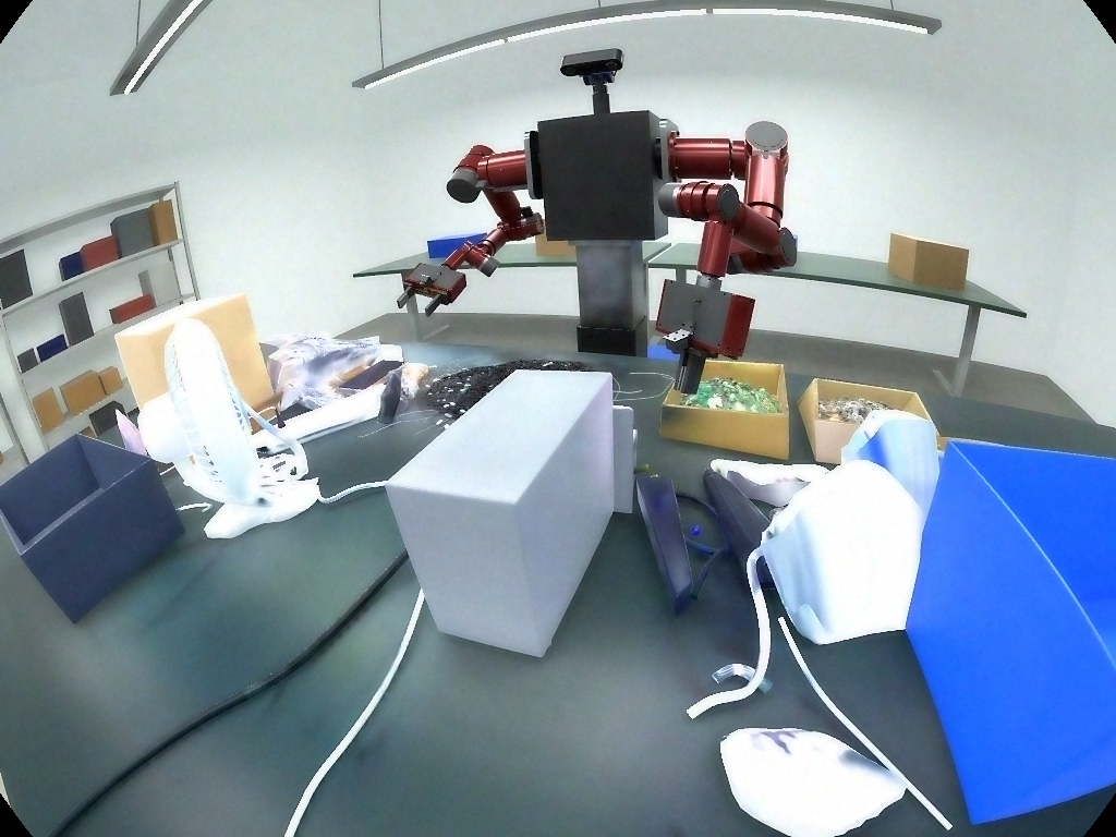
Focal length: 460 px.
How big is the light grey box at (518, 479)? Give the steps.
True size ≈ 29.1 cm
Edges: (433, 619), (585, 371)
Apparent size = sqrt((585 - 433)^2 + (619 - 371)^2) = 291 px
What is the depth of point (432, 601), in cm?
39.2
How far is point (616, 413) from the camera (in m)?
0.506
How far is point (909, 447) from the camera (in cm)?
37.6
